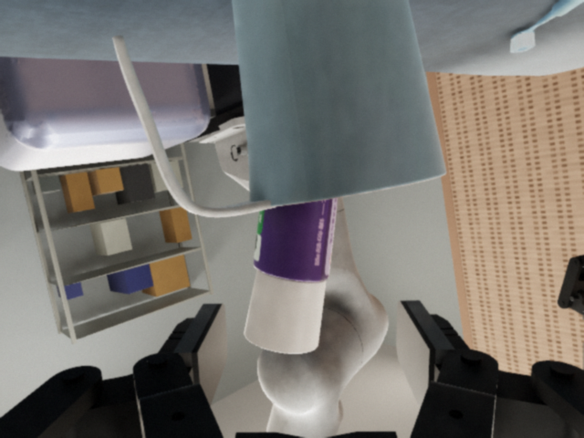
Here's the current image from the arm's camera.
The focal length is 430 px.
Estimate, in the real 3D scene, the distance from the light blue cup at (323, 67) to point (221, 316). Answer in a sentence.
The segment joining the light blue cup at (323, 67) and point (221, 316) has a length of 0.090 m.

From the viewpoint of this shot, is the toothbrush at (558, 9) under 0.68 m away?
Yep.

Looking at this photo, what's the depth of the light blue cup at (323, 67)? Answer in a sentence.
The camera is separated from the light blue cup at (323, 67) by 0.143 m.

farther from camera: point (276, 19) or point (42, 98)? Answer in a sentence.
Of point (276, 19) and point (42, 98), the one farther from the camera is point (42, 98).

Range to point (221, 316)? Answer in a sentence.
Point (221, 316) appears at a camera distance of 0.144 m.

Which of point (252, 323) or point (540, 20) is the shorter distance from the camera? Answer in a sentence.
In the depth comparison of point (252, 323) and point (540, 20), the closer one is point (252, 323).

